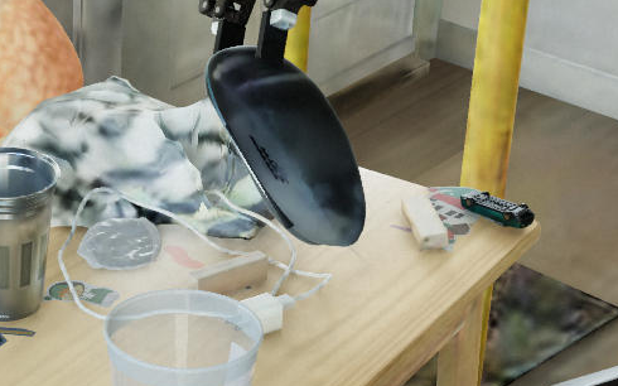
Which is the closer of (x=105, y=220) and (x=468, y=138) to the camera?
(x=105, y=220)

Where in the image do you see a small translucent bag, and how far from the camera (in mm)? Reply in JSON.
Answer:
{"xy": [109, 251], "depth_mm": 2039}

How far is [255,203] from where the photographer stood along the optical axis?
6.891 feet

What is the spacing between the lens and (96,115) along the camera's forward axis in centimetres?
211.1

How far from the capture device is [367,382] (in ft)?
6.203

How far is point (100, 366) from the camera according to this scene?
1.889 meters

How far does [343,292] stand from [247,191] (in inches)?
5.86

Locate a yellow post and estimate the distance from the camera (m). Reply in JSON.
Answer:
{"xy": [495, 138], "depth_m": 3.027}

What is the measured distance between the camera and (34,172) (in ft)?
6.397

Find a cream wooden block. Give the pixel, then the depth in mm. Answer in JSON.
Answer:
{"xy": [428, 240], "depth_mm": 2090}

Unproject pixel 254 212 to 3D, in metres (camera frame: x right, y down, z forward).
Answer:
(-0.049, 0.017, 2.098)

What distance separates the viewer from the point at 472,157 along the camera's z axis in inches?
120.03

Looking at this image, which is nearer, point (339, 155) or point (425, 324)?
point (339, 155)

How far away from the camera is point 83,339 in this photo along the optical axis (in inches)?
75.73

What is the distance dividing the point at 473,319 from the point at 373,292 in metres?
0.169

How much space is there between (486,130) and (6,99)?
0.610 meters

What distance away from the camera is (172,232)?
2.097m

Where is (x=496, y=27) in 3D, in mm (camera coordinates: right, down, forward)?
(235, -208, 2959)

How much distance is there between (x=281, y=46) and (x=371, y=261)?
0.368 meters

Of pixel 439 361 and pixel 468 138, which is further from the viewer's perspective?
pixel 468 138
